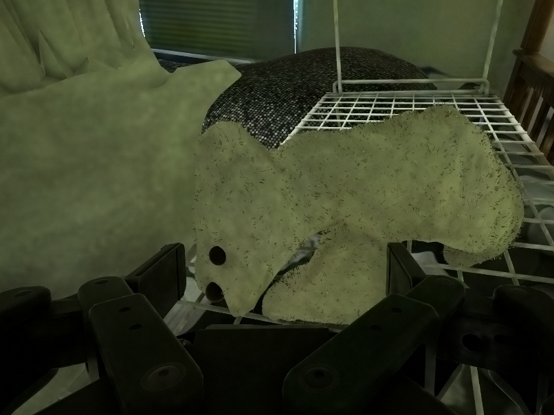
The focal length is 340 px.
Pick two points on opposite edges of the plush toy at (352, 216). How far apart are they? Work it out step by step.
Physical size ≈ 16.0 cm
Opposite edges: (193, 228), (523, 204)
Size in the image = sqrt((523 - 193)^2 + (228 - 204)^2) = 331 px
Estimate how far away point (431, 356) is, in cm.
7.8
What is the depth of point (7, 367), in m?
0.088
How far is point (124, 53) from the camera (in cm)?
16.9
